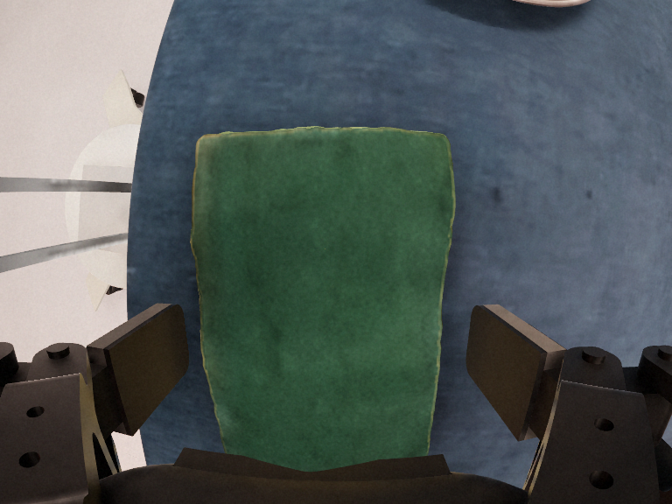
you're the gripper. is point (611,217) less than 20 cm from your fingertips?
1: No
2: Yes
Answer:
2
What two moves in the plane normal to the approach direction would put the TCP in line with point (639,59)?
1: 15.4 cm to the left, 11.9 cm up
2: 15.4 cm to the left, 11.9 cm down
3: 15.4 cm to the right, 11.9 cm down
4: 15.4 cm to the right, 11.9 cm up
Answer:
4
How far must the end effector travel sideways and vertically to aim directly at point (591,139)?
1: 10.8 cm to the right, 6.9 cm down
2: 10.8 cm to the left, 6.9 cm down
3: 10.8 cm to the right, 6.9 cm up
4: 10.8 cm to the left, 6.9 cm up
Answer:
3
